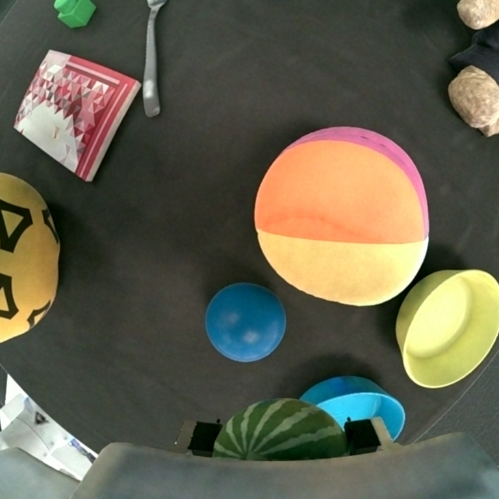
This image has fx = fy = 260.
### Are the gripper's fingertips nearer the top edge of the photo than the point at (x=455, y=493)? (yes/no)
yes

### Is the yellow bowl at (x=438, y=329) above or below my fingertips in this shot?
above

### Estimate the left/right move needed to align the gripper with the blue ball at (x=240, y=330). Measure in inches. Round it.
left by 1 inch

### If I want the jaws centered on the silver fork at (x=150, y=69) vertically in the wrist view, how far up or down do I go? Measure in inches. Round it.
up by 9 inches

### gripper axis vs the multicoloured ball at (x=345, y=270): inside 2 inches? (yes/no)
no

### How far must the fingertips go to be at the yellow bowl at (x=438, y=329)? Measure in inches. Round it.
~9 inches

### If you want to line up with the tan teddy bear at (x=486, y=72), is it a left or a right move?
right

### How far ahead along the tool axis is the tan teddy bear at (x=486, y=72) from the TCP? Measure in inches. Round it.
~4 inches

